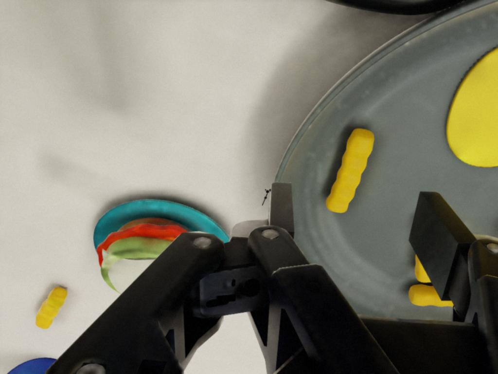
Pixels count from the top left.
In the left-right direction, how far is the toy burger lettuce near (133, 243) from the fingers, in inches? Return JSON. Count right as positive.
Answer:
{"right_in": -4.5}
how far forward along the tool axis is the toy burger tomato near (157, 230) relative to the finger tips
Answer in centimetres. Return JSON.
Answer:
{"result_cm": 8.4}
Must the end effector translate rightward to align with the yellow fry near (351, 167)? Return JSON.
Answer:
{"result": true}
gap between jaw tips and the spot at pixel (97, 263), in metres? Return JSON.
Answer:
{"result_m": 0.233}
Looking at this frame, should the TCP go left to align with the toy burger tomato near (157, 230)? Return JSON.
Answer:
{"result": true}
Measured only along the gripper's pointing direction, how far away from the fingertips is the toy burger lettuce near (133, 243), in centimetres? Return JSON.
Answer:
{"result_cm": 8.1}
